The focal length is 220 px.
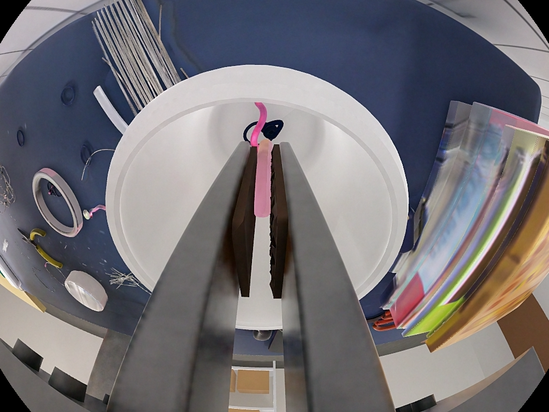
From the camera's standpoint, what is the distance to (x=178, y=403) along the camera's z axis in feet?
0.041

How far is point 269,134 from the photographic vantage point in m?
0.138

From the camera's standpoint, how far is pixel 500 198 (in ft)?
0.293

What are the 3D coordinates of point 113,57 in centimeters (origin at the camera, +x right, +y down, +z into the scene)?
(-11.6, -10.8, 10.3)

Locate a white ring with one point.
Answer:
[38,176]

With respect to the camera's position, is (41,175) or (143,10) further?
(41,175)

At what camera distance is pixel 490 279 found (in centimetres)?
10.6

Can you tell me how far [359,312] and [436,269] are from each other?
0.201 meters

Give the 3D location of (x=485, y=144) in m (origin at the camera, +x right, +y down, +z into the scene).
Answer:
(0.163, -0.048, 0.109)

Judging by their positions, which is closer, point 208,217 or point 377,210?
point 208,217

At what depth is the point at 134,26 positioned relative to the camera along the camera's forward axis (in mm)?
93

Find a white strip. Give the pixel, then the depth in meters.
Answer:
[105, 102], 0.117 meters

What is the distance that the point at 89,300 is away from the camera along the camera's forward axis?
234mm

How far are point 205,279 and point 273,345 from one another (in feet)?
1.195

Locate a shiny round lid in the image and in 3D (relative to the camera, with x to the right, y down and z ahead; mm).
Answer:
(79,290), at (-293, 127, 221)

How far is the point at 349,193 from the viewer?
0.079 meters

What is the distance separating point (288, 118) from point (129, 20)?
140mm

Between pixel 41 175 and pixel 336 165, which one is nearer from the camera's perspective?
pixel 336 165

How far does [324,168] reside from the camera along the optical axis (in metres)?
0.123

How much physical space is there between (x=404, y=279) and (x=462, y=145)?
0.148 metres
